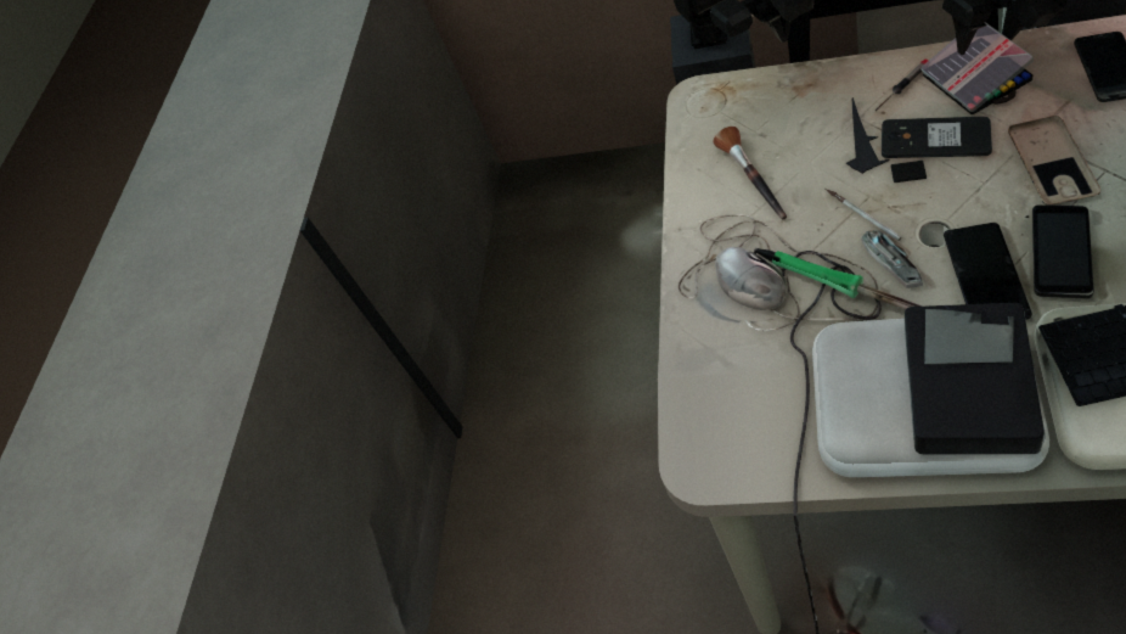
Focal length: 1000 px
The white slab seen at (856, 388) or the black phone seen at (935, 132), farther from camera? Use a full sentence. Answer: Depth comparison of the white slab seen at (856, 388) and the black phone seen at (935, 132): the farther is the black phone.
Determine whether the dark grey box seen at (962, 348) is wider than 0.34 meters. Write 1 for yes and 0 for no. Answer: 0
